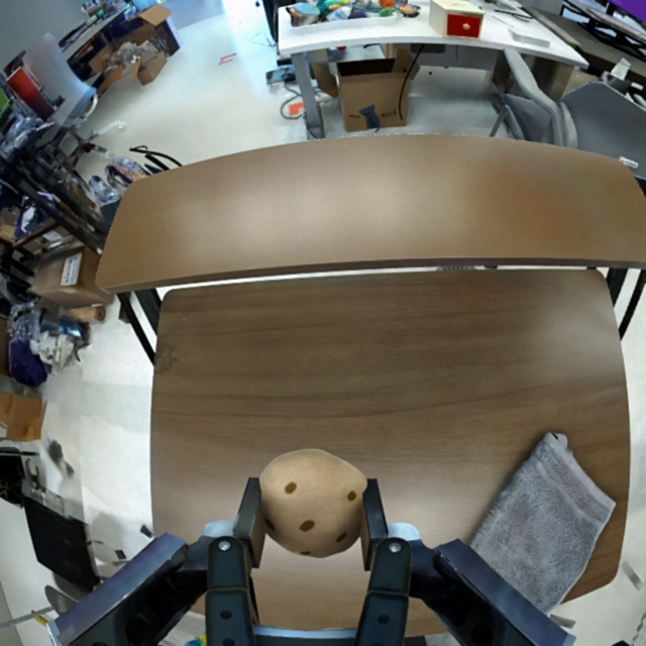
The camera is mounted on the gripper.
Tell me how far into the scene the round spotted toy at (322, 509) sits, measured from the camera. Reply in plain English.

The scene depth at the round spotted toy at (322, 509) is 10.7 cm.

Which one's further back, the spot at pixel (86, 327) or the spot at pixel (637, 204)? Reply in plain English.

In terms of distance to the camera, between the spot at pixel (86, 327) and the spot at pixel (637, 204) the larger belongs to the spot at pixel (86, 327).

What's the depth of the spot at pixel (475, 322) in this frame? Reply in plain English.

From the lens, the spot at pixel (475, 322) is about 33.4 cm away.

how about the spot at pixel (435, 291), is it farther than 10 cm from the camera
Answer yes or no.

yes

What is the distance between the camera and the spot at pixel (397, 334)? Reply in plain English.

The camera sees the spot at pixel (397, 334) at a depth of 34.4 cm.

